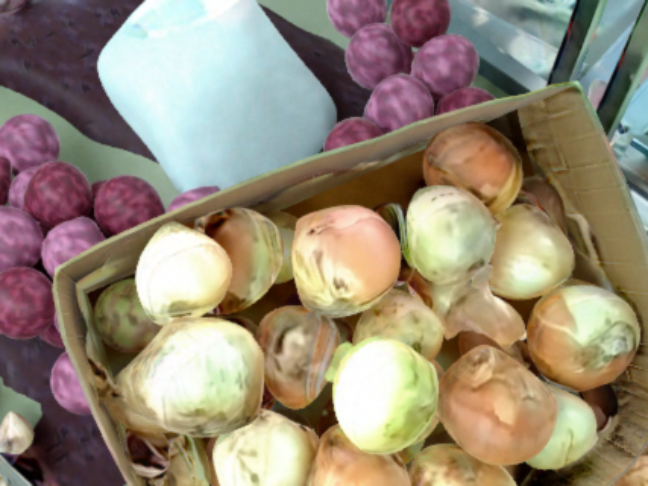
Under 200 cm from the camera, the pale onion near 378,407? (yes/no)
yes
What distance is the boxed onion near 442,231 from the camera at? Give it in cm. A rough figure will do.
99 cm
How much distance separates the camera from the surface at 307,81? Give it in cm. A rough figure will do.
137 cm
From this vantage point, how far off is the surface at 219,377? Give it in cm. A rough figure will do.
90 cm
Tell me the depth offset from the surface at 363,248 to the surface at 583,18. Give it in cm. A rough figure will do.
24 cm
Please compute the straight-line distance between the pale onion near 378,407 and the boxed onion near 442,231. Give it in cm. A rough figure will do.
17 cm
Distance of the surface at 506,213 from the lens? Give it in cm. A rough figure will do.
108 cm
